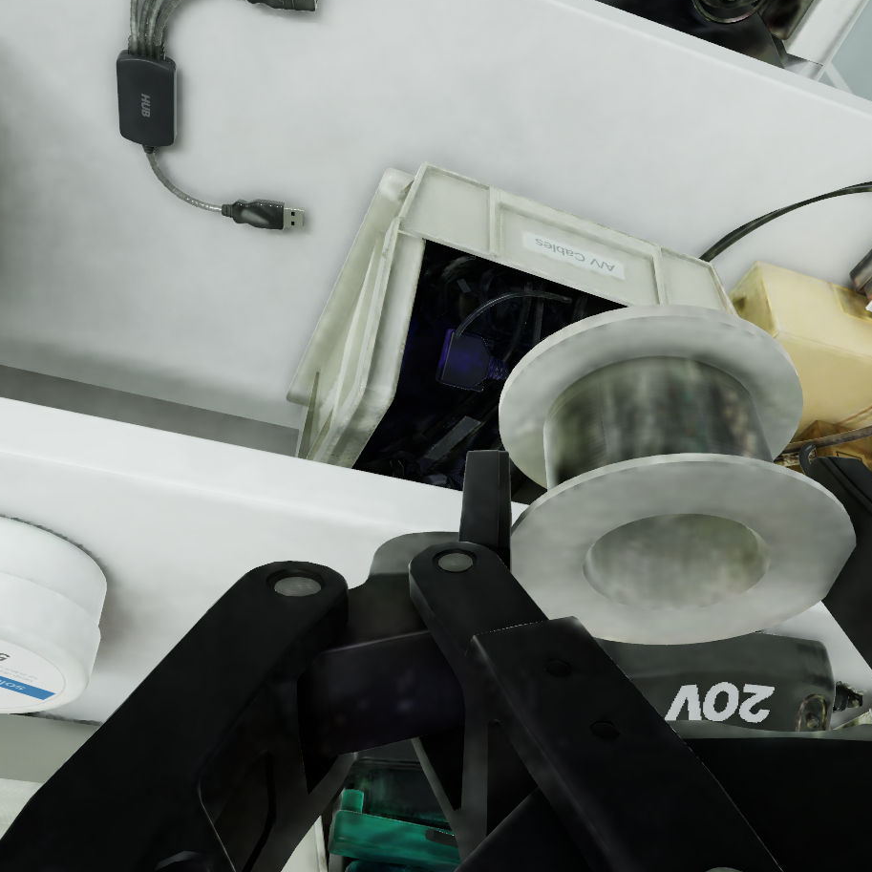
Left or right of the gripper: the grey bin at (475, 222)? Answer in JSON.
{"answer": "left"}

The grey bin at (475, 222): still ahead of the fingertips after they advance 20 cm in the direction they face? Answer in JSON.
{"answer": true}

